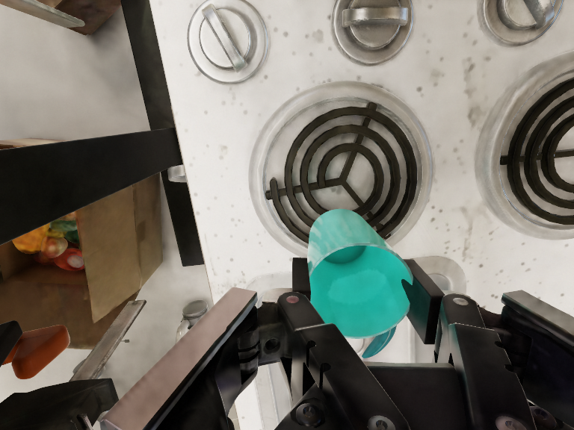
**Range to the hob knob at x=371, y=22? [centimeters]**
20.5

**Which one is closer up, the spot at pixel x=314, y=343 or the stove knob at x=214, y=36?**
spot at pixel x=314, y=343

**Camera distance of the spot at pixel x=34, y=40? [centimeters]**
72.7

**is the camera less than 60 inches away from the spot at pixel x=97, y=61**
yes

